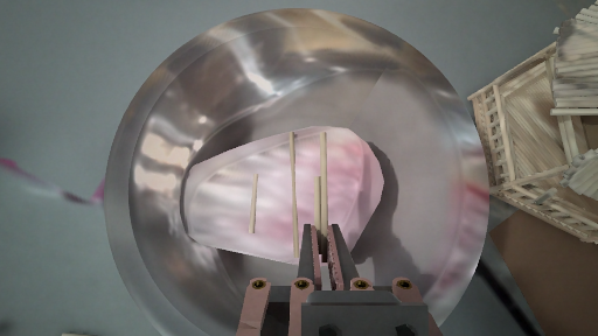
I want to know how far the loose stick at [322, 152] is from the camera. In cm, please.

20.3

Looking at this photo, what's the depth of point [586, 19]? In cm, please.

24.3

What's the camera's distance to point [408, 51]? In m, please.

0.243

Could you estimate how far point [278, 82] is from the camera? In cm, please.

29.4

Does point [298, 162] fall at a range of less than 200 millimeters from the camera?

no

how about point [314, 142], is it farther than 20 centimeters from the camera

yes

